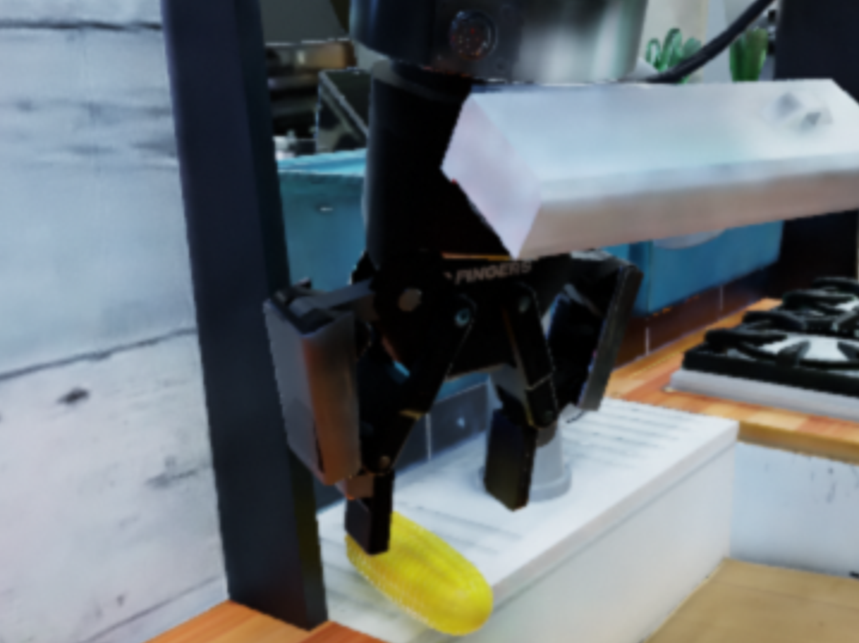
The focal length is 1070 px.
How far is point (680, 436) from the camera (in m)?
0.633
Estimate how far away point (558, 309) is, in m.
0.416
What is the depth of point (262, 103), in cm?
37.4
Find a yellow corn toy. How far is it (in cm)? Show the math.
Location: (451, 605)
Edges: (395, 604), (443, 540)
Size in the image = √((443 − 395)² + (604 − 540)²) = 80 px
Real size ≈ 3.2 cm
Distance from the camera = focal length × real size / size in the image = 1070 × 3.2 / 80 = 42.8 cm
